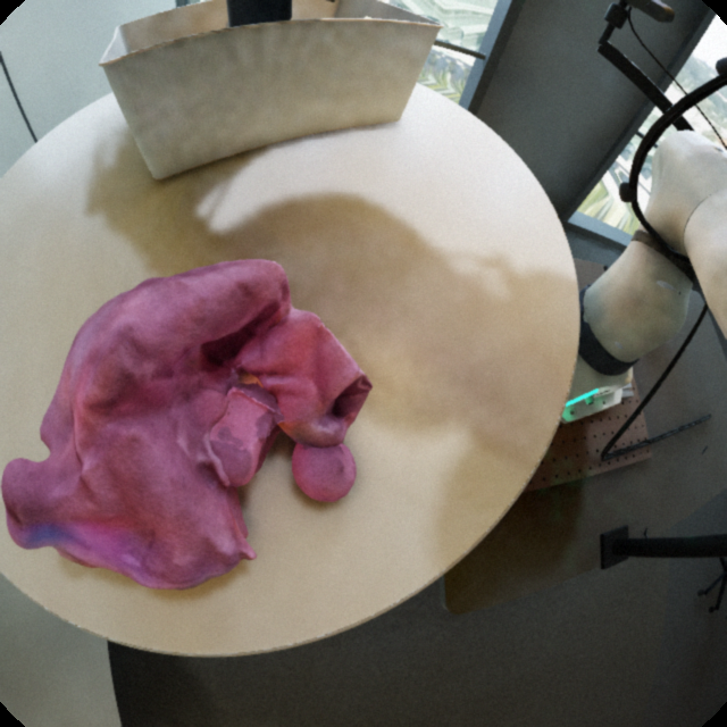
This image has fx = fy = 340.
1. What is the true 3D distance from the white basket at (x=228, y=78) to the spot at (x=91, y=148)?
About 28.9 cm apart.
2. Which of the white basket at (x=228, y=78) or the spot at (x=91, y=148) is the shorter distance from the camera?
The white basket at (x=228, y=78).
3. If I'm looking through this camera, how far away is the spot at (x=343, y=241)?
Around 29.7 cm.
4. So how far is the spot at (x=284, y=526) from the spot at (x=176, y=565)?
It comes to 8.8 cm.
